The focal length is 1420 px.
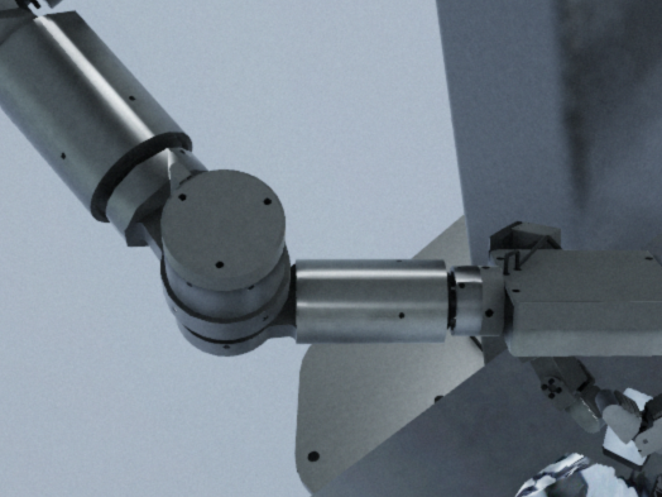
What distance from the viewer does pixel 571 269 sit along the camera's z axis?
851 millimetres

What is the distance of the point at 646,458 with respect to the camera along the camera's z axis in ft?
2.96

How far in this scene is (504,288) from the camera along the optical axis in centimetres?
82.8

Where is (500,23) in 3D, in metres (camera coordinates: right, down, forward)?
(0.124, -0.164, 1.024)

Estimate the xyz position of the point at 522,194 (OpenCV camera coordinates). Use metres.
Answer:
(0.156, -0.044, 1.147)

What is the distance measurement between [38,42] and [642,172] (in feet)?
1.76

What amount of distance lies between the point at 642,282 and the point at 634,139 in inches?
12.24

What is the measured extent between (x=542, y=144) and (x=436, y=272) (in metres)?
0.29

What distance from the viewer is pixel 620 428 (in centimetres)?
83.4

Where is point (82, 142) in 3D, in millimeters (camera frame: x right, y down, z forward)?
(-140, -60, 808)

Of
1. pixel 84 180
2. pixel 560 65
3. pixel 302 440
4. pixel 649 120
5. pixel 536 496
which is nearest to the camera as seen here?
pixel 84 180

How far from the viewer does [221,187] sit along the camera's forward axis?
0.76 m

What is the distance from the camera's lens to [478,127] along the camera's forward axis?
3.724 feet

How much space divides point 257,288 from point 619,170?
458 millimetres

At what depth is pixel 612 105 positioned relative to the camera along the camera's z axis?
106.6 centimetres

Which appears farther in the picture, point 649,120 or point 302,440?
point 302,440

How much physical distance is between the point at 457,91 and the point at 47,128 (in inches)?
16.01

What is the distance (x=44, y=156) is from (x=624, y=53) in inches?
17.58

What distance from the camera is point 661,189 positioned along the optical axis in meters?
1.19

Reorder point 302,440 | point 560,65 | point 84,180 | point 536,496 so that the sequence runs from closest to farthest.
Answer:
point 84,180, point 536,496, point 560,65, point 302,440

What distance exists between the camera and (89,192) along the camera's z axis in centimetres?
81.1

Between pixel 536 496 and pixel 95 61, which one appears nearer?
pixel 95 61

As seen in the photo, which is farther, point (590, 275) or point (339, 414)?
point (339, 414)
